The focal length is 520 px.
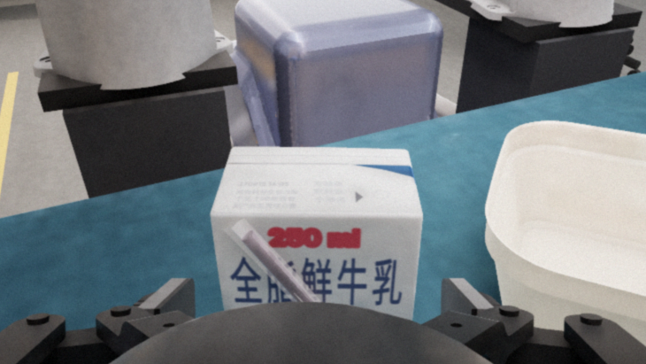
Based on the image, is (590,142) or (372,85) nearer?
(590,142)

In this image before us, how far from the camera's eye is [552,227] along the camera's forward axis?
30.5 centimetres

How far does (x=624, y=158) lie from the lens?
0.29m

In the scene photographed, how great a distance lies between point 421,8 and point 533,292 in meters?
0.46

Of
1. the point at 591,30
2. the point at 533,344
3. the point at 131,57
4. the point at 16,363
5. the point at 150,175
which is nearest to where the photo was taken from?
the point at 16,363

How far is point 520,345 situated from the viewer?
0.13 metres

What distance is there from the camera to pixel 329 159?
17.6cm

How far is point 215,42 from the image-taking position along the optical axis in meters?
0.51

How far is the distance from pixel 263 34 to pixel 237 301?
1.488ft

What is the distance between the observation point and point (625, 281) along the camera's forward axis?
0.887ft

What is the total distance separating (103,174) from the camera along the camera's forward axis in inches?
19.19

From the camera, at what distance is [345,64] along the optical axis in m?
0.56

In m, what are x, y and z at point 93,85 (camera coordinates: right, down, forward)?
(-0.200, -0.084, 0.452)

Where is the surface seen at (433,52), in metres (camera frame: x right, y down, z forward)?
(0.127, -0.149, 0.597)

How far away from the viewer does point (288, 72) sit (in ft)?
1.79

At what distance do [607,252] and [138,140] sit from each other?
390mm

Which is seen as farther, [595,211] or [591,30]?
[591,30]

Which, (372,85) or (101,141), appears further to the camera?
(372,85)

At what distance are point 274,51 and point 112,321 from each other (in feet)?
1.48

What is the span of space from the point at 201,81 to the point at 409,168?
35.4 centimetres

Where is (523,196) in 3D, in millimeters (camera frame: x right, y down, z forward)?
(117, 8, 301)

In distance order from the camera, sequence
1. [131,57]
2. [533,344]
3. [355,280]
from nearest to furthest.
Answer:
1. [533,344]
2. [355,280]
3. [131,57]

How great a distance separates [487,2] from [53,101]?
1.670 ft
